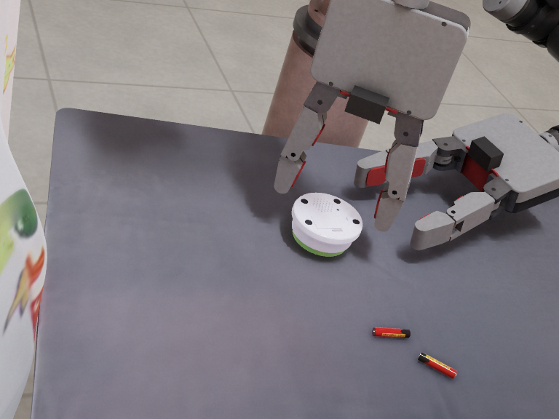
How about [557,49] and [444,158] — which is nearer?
[444,158]

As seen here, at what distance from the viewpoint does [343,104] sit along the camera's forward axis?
1.25 meters

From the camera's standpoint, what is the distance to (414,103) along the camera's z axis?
89.7 centimetres

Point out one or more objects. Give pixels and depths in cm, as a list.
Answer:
- red battery [391, 334]: 94.1 cm
- white battery compartment cover [338, 220]: 101.8 cm

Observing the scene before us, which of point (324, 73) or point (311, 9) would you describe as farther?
point (311, 9)

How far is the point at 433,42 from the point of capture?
2.806 feet

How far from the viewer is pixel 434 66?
86.9cm

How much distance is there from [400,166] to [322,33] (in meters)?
0.18

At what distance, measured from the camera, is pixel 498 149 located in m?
1.11

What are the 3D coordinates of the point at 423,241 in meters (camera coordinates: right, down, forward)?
(0.177, 0.040, 1.036)

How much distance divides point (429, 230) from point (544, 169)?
21.2 centimetres

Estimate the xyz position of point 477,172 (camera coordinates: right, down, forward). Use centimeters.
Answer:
(26.9, -5.1, 113.8)

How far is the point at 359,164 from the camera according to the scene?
110.4cm

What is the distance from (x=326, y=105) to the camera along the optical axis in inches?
36.58

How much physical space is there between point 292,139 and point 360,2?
0.18 m

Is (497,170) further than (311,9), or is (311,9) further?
(311,9)

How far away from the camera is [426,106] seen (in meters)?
0.90

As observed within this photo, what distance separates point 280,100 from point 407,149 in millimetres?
400
